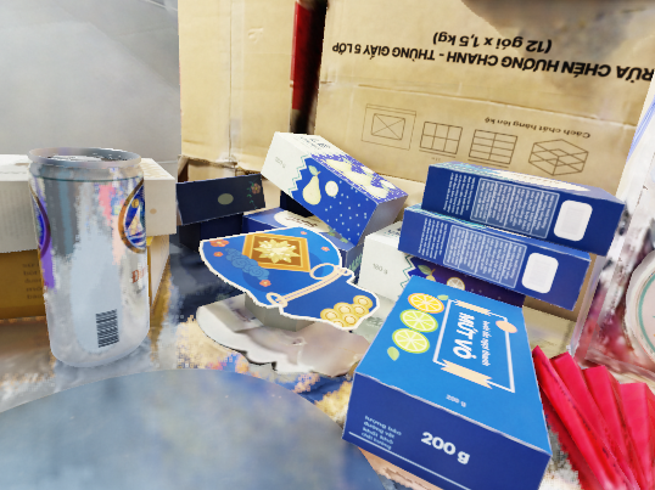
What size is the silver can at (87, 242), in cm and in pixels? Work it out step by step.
Actual size ≈ 14.0 cm
Opposite edges: (84, 147), (93, 365)
Size in the image = sqrt((93 - 84)^2 + (365 - 147)^2) = 218 px
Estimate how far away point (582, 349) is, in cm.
27.4
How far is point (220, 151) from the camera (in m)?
0.517
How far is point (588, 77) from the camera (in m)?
0.331
